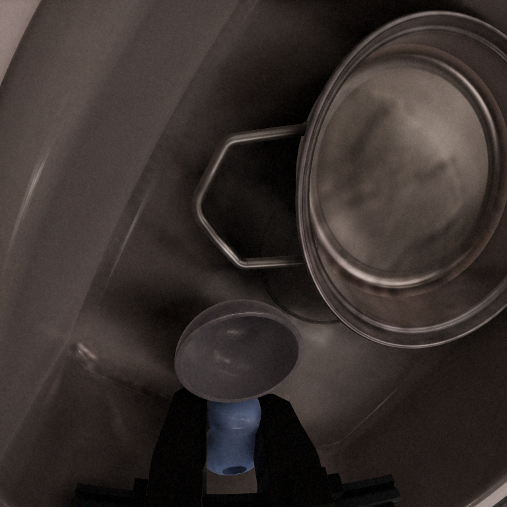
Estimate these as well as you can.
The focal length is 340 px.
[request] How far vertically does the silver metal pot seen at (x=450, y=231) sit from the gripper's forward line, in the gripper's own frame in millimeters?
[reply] 68 mm up
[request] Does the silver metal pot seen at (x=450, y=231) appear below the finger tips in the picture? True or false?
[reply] false
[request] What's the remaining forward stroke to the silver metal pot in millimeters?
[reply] 16 mm
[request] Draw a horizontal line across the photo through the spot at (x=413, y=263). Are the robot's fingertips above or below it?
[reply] below
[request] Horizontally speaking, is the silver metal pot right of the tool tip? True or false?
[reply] true
